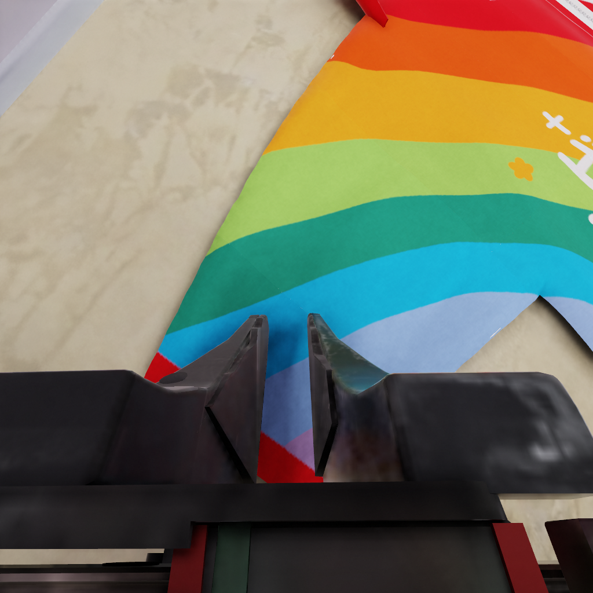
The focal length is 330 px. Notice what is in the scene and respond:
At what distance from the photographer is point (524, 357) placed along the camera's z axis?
191 millimetres

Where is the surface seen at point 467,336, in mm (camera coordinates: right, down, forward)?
(92, 22, 177)

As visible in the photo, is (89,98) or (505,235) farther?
(89,98)

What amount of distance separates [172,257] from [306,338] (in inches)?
3.68

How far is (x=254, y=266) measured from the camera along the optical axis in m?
0.178

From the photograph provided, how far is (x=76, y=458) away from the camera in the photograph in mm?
32

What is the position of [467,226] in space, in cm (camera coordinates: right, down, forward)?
(9.7, -4.0, 18.6)

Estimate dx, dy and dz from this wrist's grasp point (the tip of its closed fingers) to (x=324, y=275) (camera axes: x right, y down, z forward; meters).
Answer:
(0.020, -0.016, 0.028)

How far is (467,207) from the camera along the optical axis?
0.191 meters

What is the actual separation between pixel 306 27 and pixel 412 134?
0.390ft

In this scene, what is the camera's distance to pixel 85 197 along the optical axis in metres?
0.200

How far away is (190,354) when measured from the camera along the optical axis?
16.7cm

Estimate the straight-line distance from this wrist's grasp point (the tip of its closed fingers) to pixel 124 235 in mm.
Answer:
116

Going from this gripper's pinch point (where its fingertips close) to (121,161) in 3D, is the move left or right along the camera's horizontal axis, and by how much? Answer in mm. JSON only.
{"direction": "left", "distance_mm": 105}

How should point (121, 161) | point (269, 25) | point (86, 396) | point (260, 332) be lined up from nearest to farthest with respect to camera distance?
point (86, 396) < point (260, 332) < point (121, 161) < point (269, 25)

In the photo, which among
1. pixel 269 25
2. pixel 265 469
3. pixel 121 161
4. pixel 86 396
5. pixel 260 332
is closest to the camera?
pixel 86 396

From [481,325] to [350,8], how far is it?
0.245 m

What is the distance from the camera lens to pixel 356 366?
0.086 m

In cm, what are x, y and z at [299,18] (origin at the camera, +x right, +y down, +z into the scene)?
(0.2, -20.2, 23.9)

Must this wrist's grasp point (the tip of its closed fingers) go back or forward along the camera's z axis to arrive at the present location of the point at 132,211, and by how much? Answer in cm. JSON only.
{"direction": "forward", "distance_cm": 5.2}

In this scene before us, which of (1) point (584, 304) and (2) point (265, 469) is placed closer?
(2) point (265, 469)

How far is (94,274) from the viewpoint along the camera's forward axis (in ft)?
0.622

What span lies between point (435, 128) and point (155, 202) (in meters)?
0.179

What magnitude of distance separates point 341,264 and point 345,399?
12.0cm

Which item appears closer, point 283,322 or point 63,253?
point 283,322

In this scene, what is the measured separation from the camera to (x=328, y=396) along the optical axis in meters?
0.081

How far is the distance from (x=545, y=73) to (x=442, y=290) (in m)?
0.173
